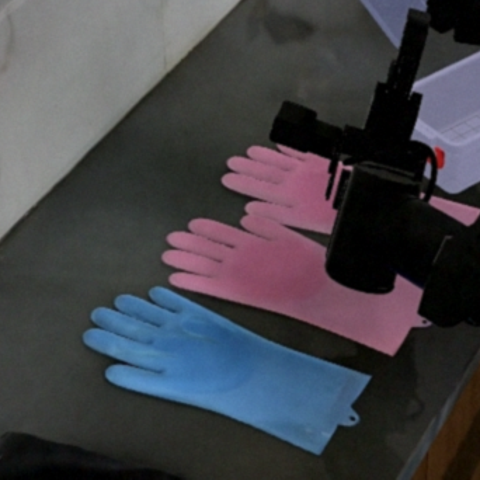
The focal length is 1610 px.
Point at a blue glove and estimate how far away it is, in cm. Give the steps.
Pixel: (198, 367)
Edges: (91, 319), (353, 410)
Size in pixels = √((353 - 91)² + (410 - 319)²) = 277 px
True size ≈ 32.3 cm
Distance from the camera = focal length × true size / size in pixels = 1610 × 32.3 / 277 = 187.7 cm
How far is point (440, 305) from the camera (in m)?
1.47
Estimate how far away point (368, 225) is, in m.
1.64
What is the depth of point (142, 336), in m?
1.82
